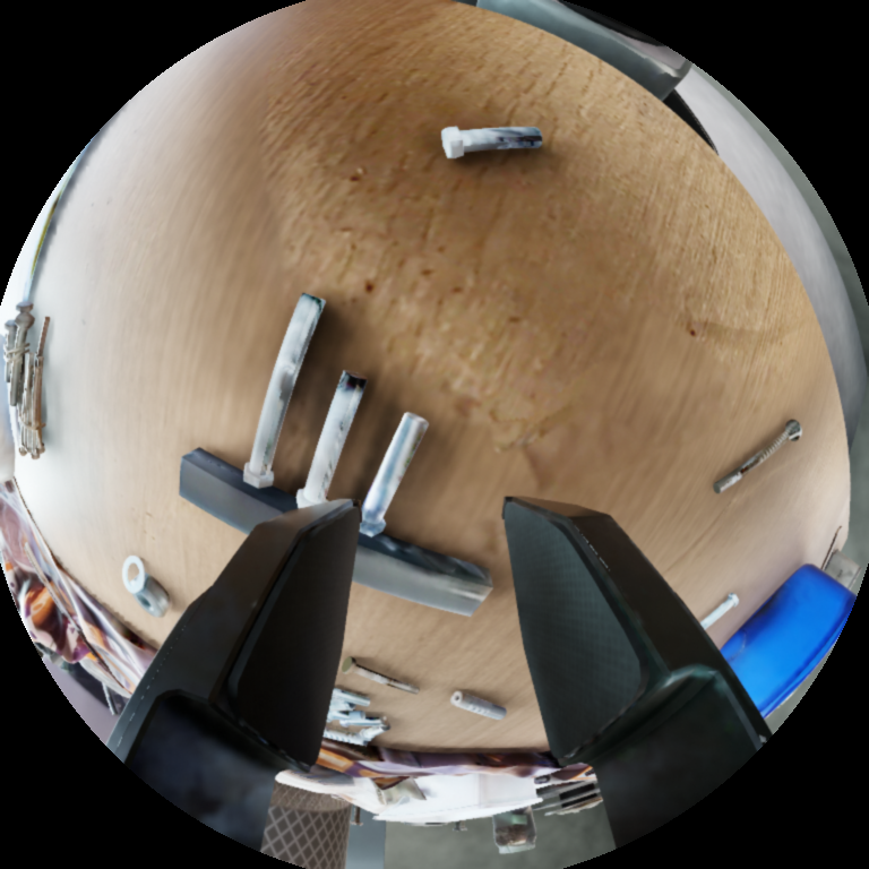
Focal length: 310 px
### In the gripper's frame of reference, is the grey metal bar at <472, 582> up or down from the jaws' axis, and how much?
4.1 centimeters down

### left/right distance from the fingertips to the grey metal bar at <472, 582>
1.2 centimeters to the right

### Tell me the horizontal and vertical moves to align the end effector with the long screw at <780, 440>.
18.5 centimeters to the right and 0.5 centimeters up

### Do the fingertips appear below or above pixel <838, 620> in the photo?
above

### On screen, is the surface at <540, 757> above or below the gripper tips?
below

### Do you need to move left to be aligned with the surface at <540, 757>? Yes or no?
no

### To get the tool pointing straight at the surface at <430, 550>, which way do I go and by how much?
0.2 centimeters to the left and 3.5 centimeters down

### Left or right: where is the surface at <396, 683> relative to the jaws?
left

